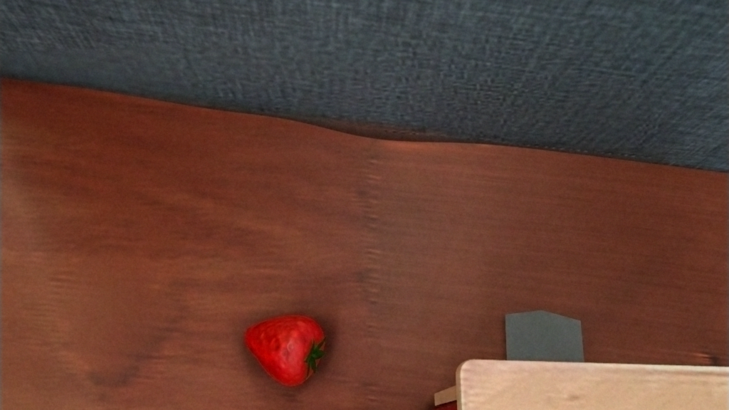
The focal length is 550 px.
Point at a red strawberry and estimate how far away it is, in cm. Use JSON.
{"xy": [284, 343], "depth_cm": 30.6}
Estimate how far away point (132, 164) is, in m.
0.386
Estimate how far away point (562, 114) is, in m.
0.378
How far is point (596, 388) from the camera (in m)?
0.247
